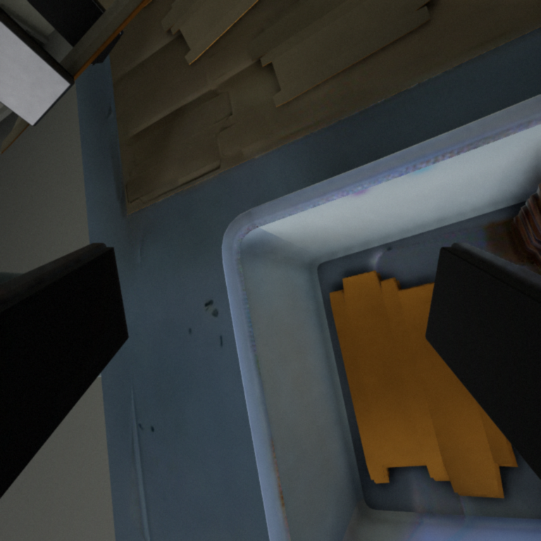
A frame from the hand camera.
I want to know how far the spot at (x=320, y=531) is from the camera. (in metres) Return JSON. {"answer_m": 0.183}
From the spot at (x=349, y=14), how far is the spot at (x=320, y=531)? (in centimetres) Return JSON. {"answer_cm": 34.9}
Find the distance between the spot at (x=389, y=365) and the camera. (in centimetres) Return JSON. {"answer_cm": 22.1}
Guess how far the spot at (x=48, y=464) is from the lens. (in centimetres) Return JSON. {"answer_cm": 154.1}
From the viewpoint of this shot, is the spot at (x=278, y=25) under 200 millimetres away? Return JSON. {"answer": false}
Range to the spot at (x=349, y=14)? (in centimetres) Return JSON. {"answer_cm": 25.4}
